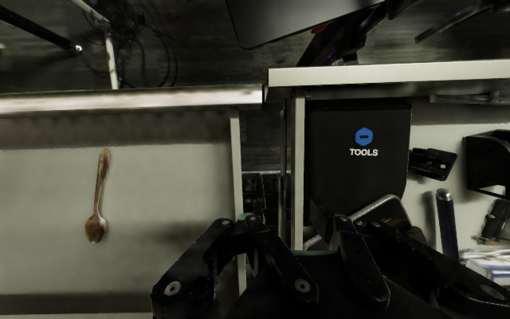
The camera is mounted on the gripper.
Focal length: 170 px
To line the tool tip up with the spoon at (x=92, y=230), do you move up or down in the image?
down
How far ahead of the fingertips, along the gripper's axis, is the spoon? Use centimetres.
10.0
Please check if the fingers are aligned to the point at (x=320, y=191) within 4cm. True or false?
false
